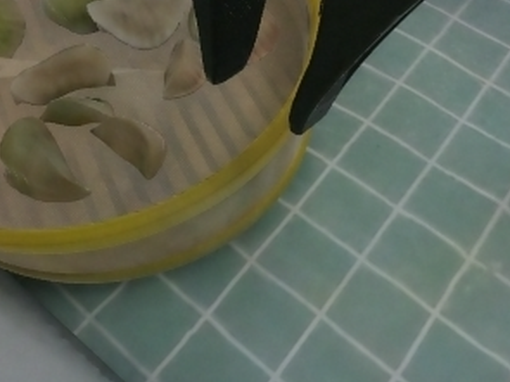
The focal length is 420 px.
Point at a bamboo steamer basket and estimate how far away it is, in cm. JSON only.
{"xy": [216, 215], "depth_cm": 20.6}
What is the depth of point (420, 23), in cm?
31.0
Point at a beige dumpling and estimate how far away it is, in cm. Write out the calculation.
Pixel: (149, 144)
Edge pixels: (108, 117), (162, 163)
Apparent size = √((162 - 108)² + (163 - 117)²) = 71 px
Actual size ≈ 3.9 cm
Distance = focal length × actual size / apparent size = 420 × 3.9 / 71 = 23.1 cm
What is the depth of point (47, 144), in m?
0.226
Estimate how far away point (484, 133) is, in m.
0.271
